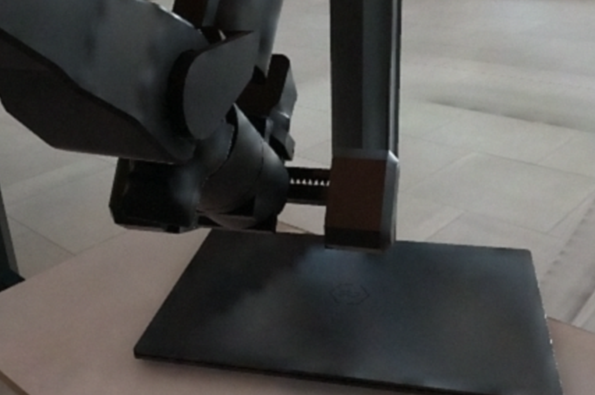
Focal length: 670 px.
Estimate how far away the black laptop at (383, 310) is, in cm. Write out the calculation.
Actual size: about 37.1 cm
Edges: (175, 285), (548, 331)
Size in the image = sqrt((548 - 175)^2 + (331 - 285)^2) = 376 px
Depth = focal length * actual size / size in the image = 670 * 37.1 / 376 = 66.1 cm
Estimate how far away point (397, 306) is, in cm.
66.7
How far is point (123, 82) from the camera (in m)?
0.236
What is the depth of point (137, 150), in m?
0.264
